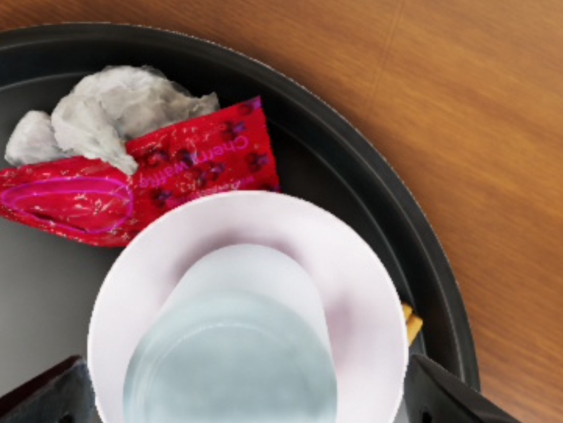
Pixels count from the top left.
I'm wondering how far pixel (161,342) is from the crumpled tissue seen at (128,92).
It comes to 11.9 centimetres.

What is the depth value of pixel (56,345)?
Roughly 17.4 centimetres from the viewpoint.

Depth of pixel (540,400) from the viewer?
18.9 centimetres, roughly.

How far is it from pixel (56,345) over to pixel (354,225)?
Looks like 16.2 centimetres.

